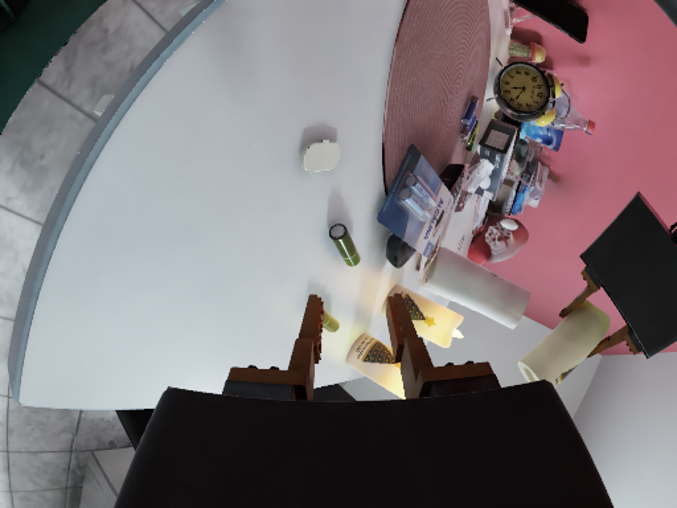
1. Kindly provide the distance between the tall cylinder at 455,270 and the green battery at 349,253.
34.9 cm
2. How far away does the green battery at 349,253 sit from the point where this was shot?
24.3 cm
3. Is the tall cylinder at 455,270 further away from the camera than the unlit cream candle at 586,328?
Yes
4. is the surface at 397,429 nearer to camera compared to the surface at 79,64
Yes
5. How far apart, point to point, are the unlit cream candle at 586,328 and the blue white battery packet at 411,229?
22.5 cm
6. Which object, the surface at 448,416 or the blue white battery packet at 411,229, has more distance to the camera?
The blue white battery packet at 411,229
